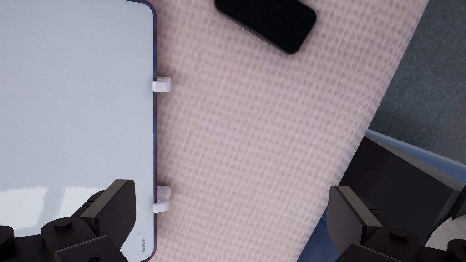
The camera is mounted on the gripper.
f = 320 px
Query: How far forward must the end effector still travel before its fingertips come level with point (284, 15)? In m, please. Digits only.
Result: 0.232
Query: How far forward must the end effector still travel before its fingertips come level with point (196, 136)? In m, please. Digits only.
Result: 0.252
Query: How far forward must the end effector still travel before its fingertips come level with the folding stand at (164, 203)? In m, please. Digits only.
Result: 0.205
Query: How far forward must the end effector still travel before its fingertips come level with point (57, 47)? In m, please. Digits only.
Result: 0.159
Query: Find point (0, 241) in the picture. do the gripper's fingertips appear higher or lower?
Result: higher
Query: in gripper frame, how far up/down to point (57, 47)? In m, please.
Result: 0.071 up
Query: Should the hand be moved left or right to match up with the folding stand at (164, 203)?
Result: left
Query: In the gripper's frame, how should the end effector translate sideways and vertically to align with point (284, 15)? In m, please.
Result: 0.053 right; 0.106 up
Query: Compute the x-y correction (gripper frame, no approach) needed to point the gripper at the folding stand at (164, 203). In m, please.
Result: 0.081 left; 0.102 down
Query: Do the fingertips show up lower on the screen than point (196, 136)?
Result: yes
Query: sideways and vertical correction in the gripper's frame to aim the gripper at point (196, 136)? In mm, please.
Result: 48 left; 34 down
